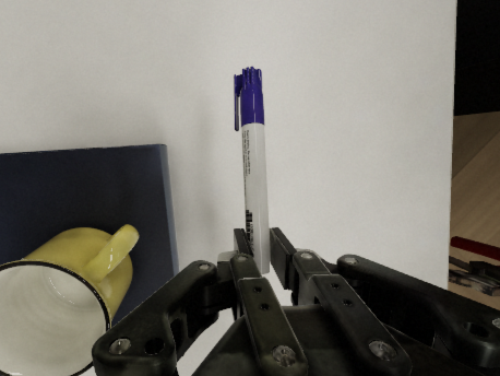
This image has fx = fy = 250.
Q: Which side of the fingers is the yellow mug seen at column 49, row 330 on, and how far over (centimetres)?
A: left: 16.9 centimetres
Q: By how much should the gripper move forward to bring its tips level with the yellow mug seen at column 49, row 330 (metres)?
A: 0.033 metres
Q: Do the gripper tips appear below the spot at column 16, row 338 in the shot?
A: no
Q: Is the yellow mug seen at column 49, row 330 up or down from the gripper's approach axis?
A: down
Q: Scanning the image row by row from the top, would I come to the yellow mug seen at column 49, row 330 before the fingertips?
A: no
